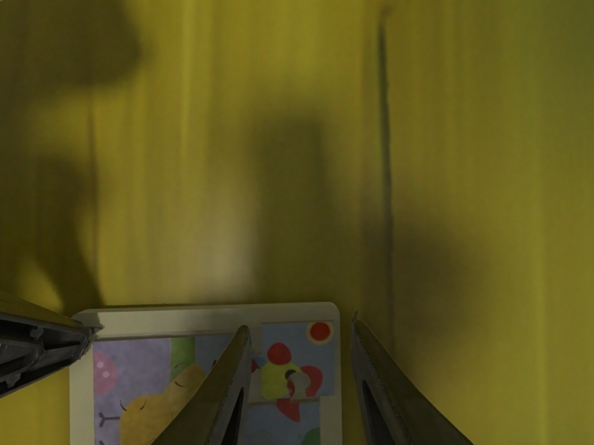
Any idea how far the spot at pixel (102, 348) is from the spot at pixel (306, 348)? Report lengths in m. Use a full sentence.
Going straight from the spot at pixel (102, 348) to the spot at pixel (306, 348) covers 0.080m.
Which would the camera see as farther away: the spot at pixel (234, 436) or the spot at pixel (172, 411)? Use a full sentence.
Of the two, the spot at pixel (234, 436) and the spot at pixel (172, 411), the farther is the spot at pixel (172, 411).
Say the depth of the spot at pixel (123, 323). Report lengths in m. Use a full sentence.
The spot at pixel (123, 323) lies at roughly 0.096m from the camera.
